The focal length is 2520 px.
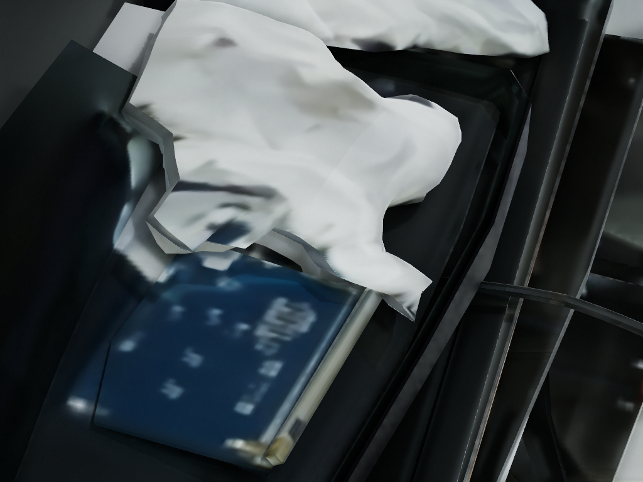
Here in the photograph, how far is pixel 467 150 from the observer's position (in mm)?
771

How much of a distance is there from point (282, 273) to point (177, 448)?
65 mm

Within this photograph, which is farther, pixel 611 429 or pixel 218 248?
pixel 611 429

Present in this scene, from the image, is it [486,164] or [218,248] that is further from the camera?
[486,164]

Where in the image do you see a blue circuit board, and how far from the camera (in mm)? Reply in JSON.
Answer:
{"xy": [208, 346], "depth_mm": 705}

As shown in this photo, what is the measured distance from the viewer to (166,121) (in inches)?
29.01

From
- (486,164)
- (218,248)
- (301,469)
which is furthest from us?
(486,164)

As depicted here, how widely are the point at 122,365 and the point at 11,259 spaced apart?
4.3 cm

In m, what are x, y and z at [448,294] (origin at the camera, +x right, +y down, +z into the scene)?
(0.036, 0.015, 0.716)

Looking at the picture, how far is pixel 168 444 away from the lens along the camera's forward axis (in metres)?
0.68

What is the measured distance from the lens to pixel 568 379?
830 mm

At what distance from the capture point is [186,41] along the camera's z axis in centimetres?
75.4

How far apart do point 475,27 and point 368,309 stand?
0.448ft

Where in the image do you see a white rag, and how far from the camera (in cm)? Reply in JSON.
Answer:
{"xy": [259, 115], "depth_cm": 72.9}

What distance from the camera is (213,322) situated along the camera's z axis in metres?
0.71

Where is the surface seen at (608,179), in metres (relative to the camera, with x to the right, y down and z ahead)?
(0.093, -0.020, 0.816)

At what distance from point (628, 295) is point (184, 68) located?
0.20m

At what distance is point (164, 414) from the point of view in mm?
689

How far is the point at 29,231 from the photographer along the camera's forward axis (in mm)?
712
